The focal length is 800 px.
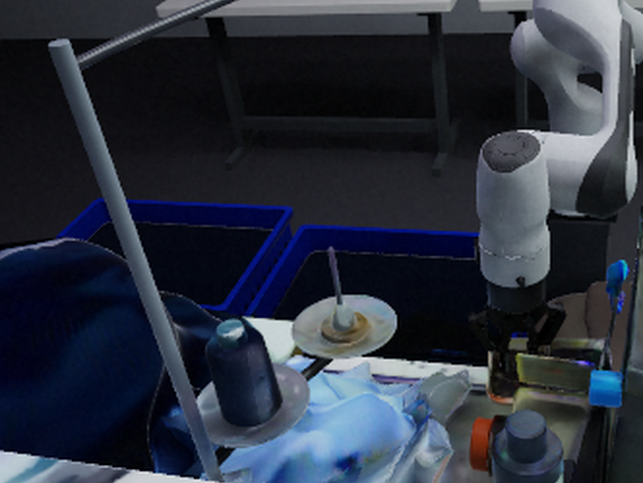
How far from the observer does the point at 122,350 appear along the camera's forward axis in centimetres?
104.6

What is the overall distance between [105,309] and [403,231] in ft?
4.325

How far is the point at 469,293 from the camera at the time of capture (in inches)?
82.43

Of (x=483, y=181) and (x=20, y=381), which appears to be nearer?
(x=483, y=181)

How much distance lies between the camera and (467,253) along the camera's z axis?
2.252 metres

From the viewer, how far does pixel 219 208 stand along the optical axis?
2582 mm

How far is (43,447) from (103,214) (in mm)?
1846

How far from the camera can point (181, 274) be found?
2395 mm

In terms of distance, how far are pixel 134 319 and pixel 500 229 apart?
492mm

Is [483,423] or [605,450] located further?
[483,423]

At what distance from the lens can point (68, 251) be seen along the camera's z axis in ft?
3.801

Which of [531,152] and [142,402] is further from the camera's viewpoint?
[142,402]

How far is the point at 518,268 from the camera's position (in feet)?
3.182

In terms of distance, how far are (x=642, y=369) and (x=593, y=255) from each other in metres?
0.855

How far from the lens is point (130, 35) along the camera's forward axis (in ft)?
2.193

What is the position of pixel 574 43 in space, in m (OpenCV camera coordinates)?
(0.327, -0.256, 1.024)

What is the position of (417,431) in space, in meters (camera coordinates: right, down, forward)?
(0.128, 0.254, 1.057)
